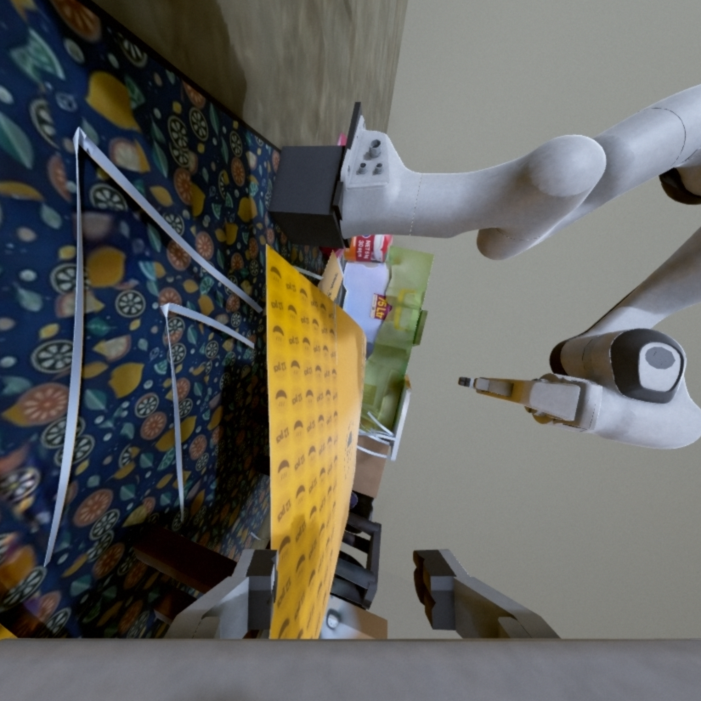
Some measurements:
1. Not the pixel distance, the real one: how far is the point at (55,346) from the yellow box sheet near (302,443)? (Unit: centimetres) Format: JSON
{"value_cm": 23.8}
2. Find the real distance, not the image one, between the white strip near (76,349) and the point at (236,494). (Unit: centimetres) Format: JSON
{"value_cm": 54.6}
3. If you measured straight from the point at (362,293) to the point at (162,139) with a ruler, what would you get? (Unit: centimetres) Format: JSON
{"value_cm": 108.6}
4. Okay, how far behind the yellow box sheet near (302,443) does the dark wooden stool near (157,539) sit? (Unit: centimetres) Format: JSON
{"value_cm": 7.6}
5. What is the direct line distance between the dark wooden stool near (157,539) and the point at (104,110)? (Unit: centimetres) Format: JSON
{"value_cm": 50.1}
6. How far do you reckon the point at (329,444) is from the point at (277,65)? (Unit: centimetres) Format: JSON
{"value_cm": 65.8}
